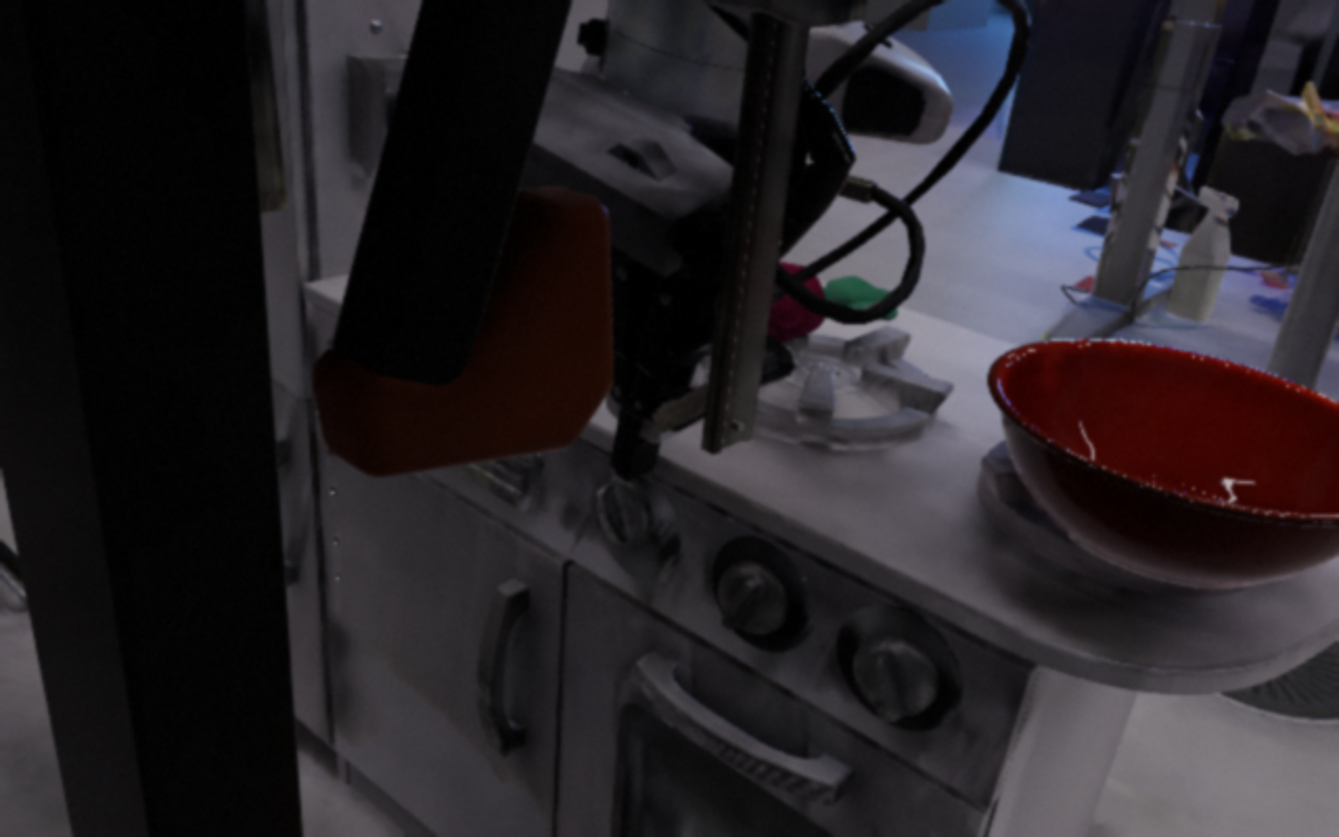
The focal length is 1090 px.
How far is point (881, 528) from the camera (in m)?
0.483
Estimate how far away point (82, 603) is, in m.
0.314
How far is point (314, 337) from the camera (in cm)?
70.0
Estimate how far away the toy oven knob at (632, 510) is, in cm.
54.5
